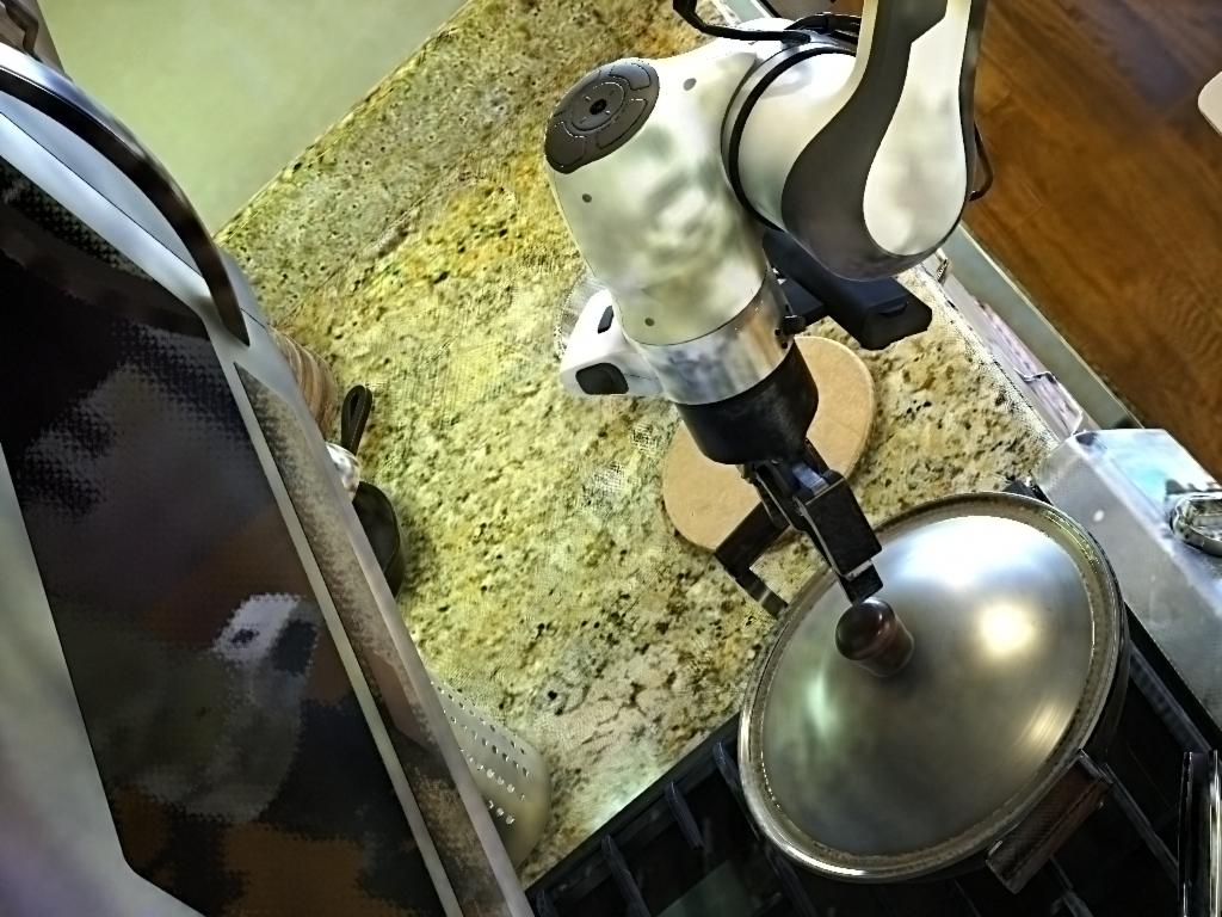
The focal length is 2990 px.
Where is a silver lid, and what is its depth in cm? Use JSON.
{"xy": [857, 697], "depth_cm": 179.2}
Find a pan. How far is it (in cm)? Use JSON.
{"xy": [1056, 820], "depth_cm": 165.3}
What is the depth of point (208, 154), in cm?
252.9
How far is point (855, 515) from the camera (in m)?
1.636
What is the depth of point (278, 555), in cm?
134.5
